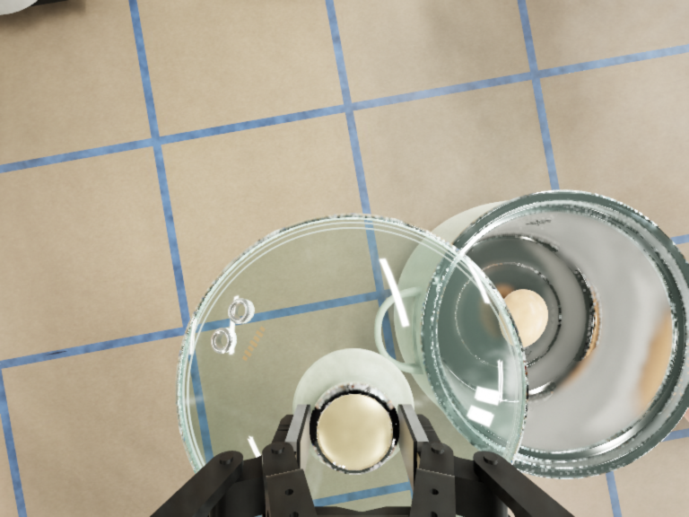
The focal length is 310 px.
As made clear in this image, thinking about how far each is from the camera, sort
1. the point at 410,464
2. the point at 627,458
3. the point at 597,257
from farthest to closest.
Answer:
the point at 597,257
the point at 627,458
the point at 410,464

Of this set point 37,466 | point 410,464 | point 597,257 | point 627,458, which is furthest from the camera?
point 37,466

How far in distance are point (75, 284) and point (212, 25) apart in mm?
367

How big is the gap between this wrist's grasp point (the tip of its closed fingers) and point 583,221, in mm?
266

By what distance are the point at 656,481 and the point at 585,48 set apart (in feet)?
1.822

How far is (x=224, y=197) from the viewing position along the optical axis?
0.384 meters

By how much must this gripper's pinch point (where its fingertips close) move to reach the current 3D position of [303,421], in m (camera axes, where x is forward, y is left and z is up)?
(-0.016, 0.025, 0.011)

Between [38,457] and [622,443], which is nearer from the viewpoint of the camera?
[622,443]

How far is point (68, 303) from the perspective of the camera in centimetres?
38.0

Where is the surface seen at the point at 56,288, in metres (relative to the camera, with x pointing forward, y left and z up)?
(0.381, 0.360, -0.037)

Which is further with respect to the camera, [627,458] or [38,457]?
[38,457]

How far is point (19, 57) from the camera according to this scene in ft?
1.259

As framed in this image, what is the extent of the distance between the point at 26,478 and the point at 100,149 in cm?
41.8

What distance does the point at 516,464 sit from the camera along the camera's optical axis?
0.249 meters

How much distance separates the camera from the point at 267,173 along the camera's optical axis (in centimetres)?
38.5

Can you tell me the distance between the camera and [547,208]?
0.261 metres

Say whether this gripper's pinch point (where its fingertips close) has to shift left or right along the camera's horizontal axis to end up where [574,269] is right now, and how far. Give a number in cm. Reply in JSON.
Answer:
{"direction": "right", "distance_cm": 24.8}

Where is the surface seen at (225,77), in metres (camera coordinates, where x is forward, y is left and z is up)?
(0.386, 0.150, 0.228)

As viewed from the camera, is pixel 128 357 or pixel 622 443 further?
pixel 128 357

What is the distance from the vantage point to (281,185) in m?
0.384

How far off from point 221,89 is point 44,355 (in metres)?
0.399

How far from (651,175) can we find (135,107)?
0.660m

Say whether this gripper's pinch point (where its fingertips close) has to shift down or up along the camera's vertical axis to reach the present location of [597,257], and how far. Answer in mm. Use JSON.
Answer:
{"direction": "up", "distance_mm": 89}

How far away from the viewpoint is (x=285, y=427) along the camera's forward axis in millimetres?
146

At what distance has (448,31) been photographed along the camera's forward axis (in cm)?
38.9

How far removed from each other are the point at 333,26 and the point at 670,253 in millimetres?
428

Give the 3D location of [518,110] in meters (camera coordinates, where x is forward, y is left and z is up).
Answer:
(0.388, -0.222, 0.188)
